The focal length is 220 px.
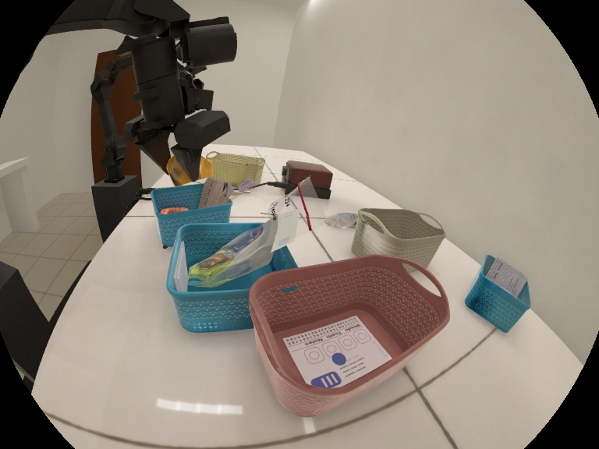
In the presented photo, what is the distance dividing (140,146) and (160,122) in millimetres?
73

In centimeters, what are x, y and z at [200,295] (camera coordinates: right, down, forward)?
(-9.3, 6.6, 18.3)

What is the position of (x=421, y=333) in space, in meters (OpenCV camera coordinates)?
(0.144, 0.128, 0.208)

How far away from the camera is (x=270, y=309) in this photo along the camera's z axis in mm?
218

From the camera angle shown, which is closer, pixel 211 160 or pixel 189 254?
pixel 189 254

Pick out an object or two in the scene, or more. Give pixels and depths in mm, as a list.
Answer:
- paper form (324, 355): 211 mm
- pink basket (391, 296): 259 mm
- white paper (179, 273): 206 mm
- clear plastic bag (281, 228): 216 mm
- blue basket (500, 315): 248 mm

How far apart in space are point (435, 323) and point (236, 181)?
2.064 feet

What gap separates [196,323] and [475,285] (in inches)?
17.35

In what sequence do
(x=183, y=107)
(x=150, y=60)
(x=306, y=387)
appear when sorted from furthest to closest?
1. (x=183, y=107)
2. (x=150, y=60)
3. (x=306, y=387)

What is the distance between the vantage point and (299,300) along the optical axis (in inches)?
9.17

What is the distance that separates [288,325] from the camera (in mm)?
244

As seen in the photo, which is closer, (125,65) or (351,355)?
(351,355)

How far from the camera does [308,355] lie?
0.210m

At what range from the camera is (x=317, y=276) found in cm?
22.7

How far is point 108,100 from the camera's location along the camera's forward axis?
1.525 ft

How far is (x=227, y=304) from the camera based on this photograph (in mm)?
201

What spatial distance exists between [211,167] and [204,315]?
0.775ft

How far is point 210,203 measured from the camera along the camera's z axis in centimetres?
45.5
